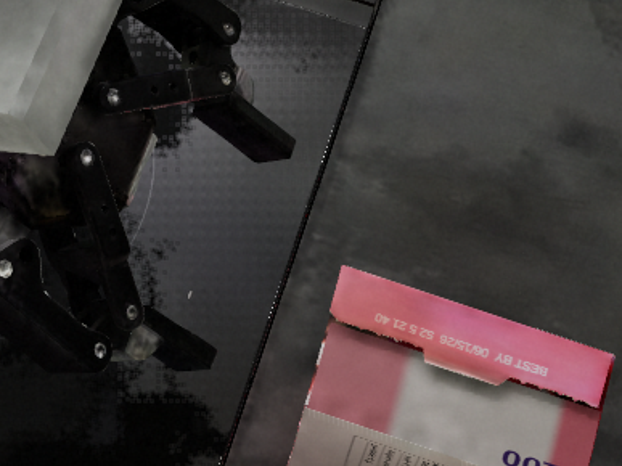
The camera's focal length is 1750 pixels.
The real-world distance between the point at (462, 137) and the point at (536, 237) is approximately 7 cm.
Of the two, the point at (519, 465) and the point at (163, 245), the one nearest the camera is the point at (519, 465).
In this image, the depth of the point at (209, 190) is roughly 92 cm.
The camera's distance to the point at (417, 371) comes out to 74 cm.
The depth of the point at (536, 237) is 93 cm.
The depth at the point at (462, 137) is 95 cm.
